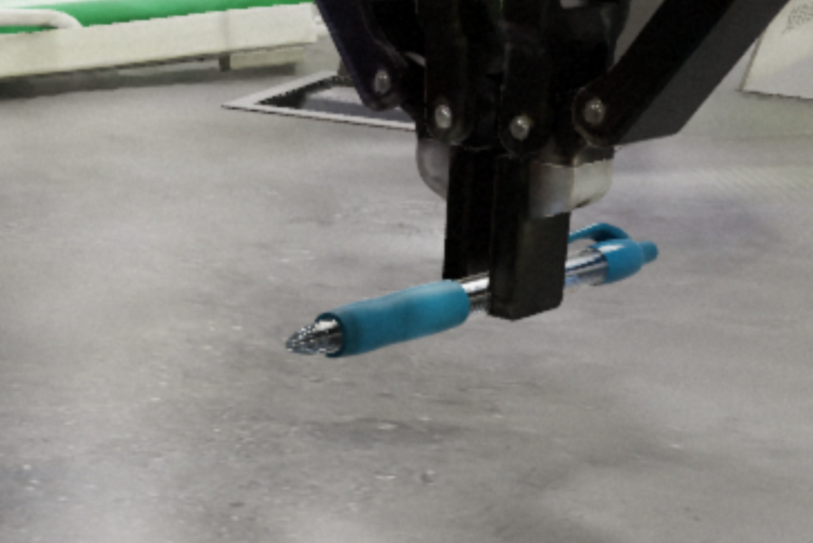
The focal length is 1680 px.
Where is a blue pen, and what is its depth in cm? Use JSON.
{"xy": [324, 336], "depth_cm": 34.0}
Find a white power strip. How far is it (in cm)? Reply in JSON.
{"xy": [280, 36], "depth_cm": 104.6}
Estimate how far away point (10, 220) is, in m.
0.719
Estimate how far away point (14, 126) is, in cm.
89.9
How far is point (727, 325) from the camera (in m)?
0.599
